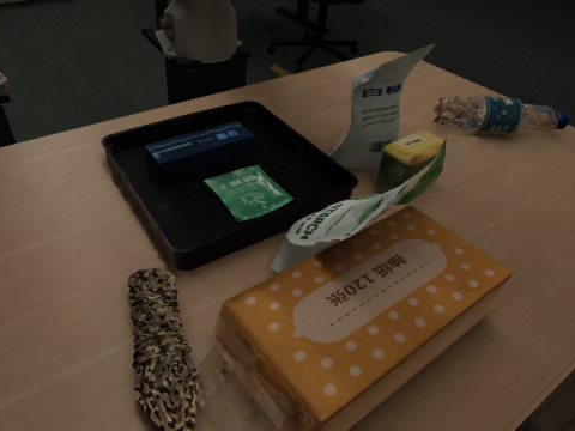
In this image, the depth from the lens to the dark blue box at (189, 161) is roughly 603 mm.
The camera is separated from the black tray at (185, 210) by 573 mm.
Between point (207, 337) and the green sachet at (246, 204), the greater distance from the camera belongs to the green sachet at (246, 204).
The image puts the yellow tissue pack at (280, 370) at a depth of 338 mm.
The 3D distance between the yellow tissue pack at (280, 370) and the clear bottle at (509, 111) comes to 653 mm.
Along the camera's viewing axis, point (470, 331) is 484 mm out.
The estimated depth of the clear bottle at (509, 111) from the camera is 777 mm.
